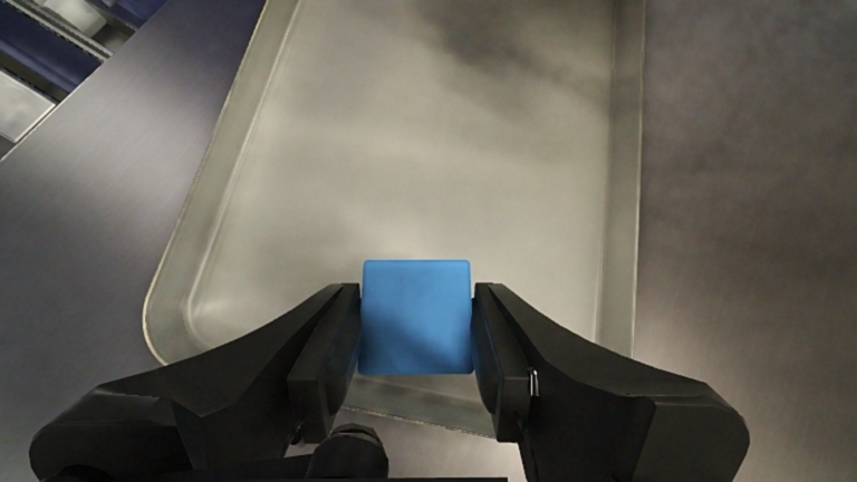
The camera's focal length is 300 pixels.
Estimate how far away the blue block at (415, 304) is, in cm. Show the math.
True size ≈ 3.7 cm
Edge pixels: (415, 260), (415, 374)
Size in pixels = 374 − 260 = 114 px
Depth = focal length × true size ÷ size in pixels = 300 × 3.7 ÷ 114 = 9.7 cm
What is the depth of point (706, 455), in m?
0.045
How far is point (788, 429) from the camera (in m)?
0.169
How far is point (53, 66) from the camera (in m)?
0.713
